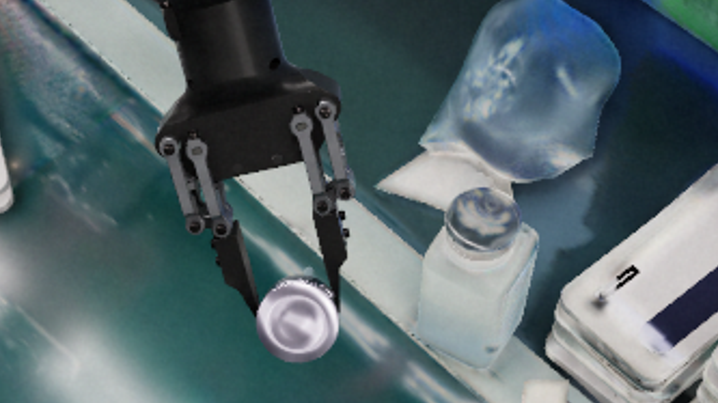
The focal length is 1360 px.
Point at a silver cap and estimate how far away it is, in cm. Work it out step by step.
Position in the image: (300, 320)
Edges: (279, 280), (317, 357)
Size in pixels = sqrt((317 - 279)^2 + (357 - 280)^2) = 86 px
Actual size ≈ 4.5 cm
Depth = focal length * actual size / size in pixels = 1360 * 4.5 / 86 = 71.2 cm
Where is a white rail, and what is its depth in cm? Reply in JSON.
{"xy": [145, 50], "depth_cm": 101.2}
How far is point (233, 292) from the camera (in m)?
0.913
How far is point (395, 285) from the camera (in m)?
0.885
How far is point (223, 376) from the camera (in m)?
0.885
